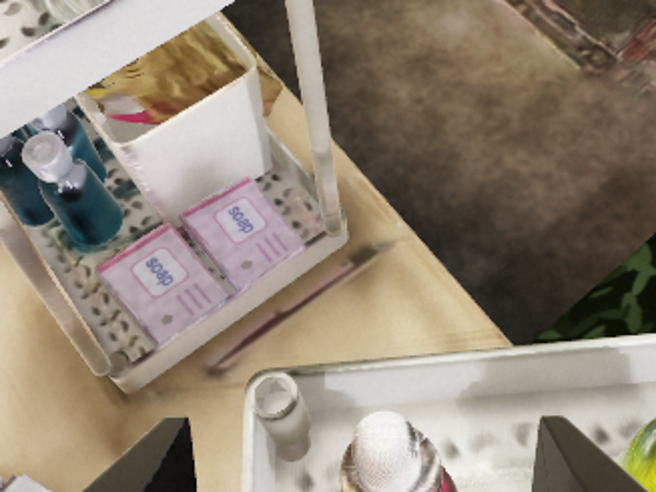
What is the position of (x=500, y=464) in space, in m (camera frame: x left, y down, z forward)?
(-0.051, 0.064, 0.274)

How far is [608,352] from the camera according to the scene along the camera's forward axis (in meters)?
0.263

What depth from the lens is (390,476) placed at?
0.612 ft

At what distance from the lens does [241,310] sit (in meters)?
0.572

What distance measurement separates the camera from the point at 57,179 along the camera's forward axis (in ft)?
1.809

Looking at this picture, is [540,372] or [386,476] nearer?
[386,476]

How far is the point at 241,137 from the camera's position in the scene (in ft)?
1.883

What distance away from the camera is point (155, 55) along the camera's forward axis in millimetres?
572

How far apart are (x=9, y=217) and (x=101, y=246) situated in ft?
0.761

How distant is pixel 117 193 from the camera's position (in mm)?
632

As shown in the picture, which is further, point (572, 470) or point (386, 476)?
point (386, 476)

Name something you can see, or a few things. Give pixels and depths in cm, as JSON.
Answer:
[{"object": "pink soap", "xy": [247, 235], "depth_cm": 58.2}, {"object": "small pink bottle", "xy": [390, 482], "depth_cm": 18.9}]

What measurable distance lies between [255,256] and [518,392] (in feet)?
1.018

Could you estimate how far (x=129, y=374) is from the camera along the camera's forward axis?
1.780ft

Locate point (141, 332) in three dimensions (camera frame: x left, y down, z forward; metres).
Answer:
(0.114, 0.052, 0.578)

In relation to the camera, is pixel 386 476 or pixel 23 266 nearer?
pixel 386 476

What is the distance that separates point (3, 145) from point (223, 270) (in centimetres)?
14.9

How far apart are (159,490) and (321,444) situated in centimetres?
19.1
